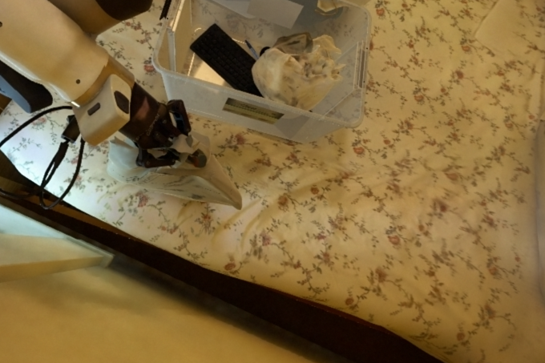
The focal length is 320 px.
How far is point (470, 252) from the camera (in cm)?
101.6
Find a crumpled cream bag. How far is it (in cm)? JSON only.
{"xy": [301, 62], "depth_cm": 89.6}
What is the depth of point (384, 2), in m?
1.231
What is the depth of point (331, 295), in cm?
91.6
